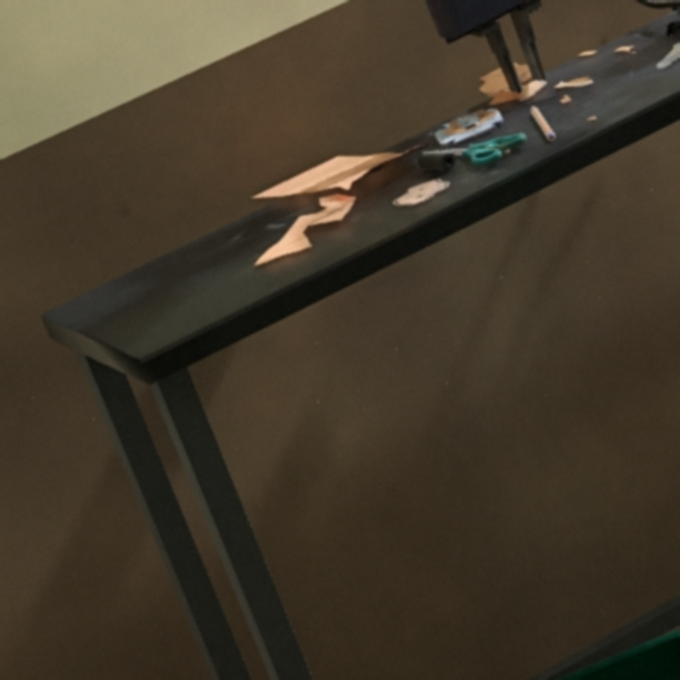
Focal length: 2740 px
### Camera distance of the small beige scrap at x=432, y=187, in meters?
2.9 metres

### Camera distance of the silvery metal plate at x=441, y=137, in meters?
3.1 metres

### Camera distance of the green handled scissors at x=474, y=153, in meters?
3.0 metres

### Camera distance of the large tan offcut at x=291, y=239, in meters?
2.9 metres

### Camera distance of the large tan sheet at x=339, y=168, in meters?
3.2 metres

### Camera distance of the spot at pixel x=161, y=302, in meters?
2.9 metres

